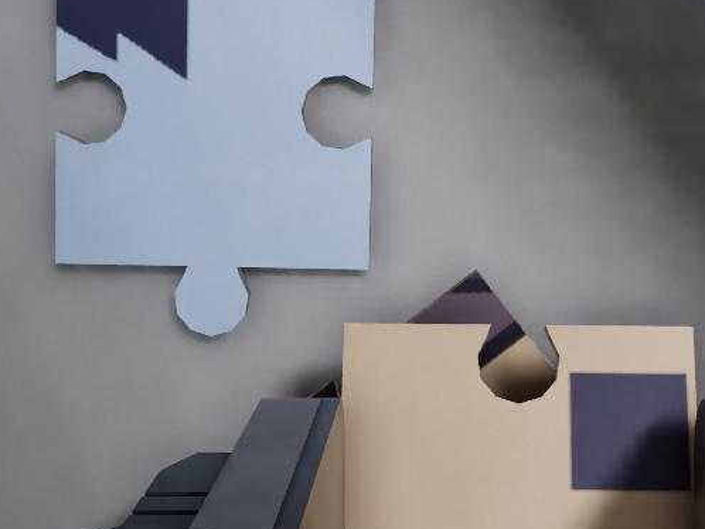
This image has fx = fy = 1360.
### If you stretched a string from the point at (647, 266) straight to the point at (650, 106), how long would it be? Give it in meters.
0.016 meters.

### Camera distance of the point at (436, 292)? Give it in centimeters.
14.1 centimeters.

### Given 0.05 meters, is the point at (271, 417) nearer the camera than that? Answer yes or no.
No.

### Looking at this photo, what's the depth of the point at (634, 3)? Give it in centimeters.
13.5 centimeters.

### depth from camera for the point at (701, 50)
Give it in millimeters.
135 millimeters.

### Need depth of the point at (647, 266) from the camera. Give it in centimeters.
13.9 centimeters.

